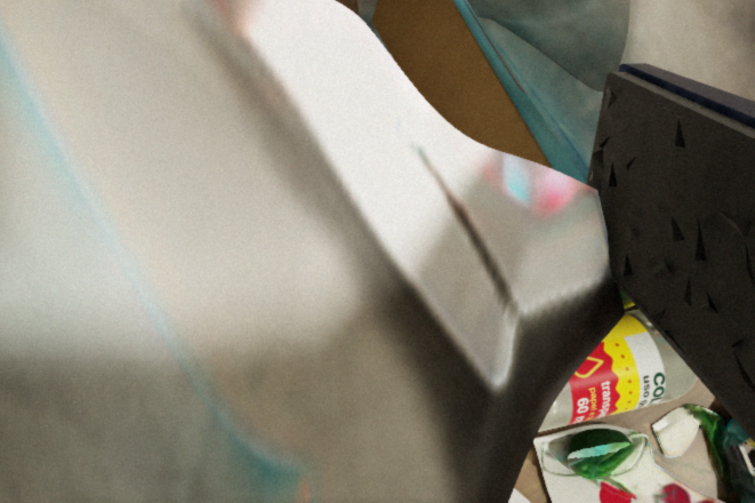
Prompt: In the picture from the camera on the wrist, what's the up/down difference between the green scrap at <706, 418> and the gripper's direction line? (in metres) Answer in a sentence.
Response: The vertical component of the green scrap at <706, 418>'s offset from the gripper axis, in the wrist image, is 0.149 m down.

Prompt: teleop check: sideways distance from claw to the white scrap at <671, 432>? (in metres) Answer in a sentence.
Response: The arm's lateral step to align the jaws with the white scrap at <671, 432> is 0.148 m right.

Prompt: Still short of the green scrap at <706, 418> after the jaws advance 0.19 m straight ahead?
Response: No.

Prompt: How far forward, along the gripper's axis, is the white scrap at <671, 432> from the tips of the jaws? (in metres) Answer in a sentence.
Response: Only counting the approach direction, the white scrap at <671, 432> is forward of the fingertip plane by 0.106 m.

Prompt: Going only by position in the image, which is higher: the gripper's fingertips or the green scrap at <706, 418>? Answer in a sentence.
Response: The gripper's fingertips are higher in the image.

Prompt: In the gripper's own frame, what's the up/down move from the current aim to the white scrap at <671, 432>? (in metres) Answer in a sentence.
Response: In the wrist view, the vertical jog that puts the tool tip in line with the white scrap at <671, 432> is 0.155 m down.

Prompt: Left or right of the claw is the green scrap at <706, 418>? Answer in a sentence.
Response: To line up with the green scrap at <706, 418>, the gripper must shift right.

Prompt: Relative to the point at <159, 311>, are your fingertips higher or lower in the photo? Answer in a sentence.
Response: In the photo, the fingertips appear higher than the point at <159, 311>.

